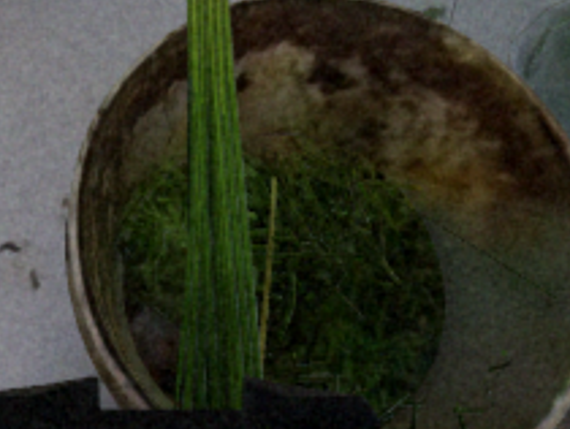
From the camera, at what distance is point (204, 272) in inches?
10.85

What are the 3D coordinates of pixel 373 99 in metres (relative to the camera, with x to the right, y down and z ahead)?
(0.063, -0.088, 0.448)

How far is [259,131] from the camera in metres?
0.508

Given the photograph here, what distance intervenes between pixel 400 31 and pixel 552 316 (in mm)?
199

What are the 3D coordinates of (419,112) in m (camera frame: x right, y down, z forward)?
(0.095, -0.075, 0.437)

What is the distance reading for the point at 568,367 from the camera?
1.037 feet

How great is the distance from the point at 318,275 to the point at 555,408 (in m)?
0.200

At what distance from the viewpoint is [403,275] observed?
18.85 inches

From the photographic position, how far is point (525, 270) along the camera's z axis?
392 mm

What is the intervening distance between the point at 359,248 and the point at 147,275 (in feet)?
0.583

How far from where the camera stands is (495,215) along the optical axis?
16.65 inches

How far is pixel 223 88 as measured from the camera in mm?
313

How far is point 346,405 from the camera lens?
0.122 metres

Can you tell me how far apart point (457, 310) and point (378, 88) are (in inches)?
7.25

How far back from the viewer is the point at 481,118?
401mm

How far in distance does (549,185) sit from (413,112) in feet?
0.363

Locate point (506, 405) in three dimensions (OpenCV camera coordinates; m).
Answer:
(0.121, 0.110, 0.337)

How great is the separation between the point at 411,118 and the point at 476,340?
170mm
